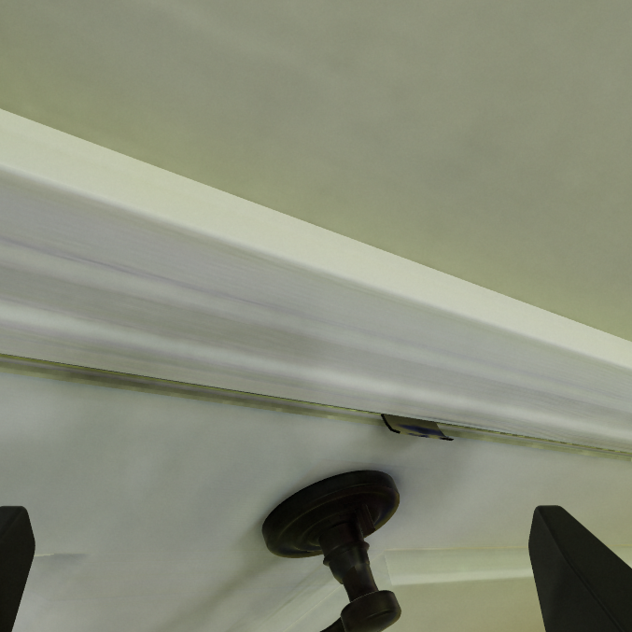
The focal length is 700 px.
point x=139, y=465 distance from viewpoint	0.24 m
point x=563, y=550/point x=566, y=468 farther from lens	Point x=566, y=468
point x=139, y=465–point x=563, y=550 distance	0.17 m
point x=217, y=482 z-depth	0.27 m
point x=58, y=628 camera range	0.32 m
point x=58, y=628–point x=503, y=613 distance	0.41 m
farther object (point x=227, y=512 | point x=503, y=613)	Point x=503, y=613
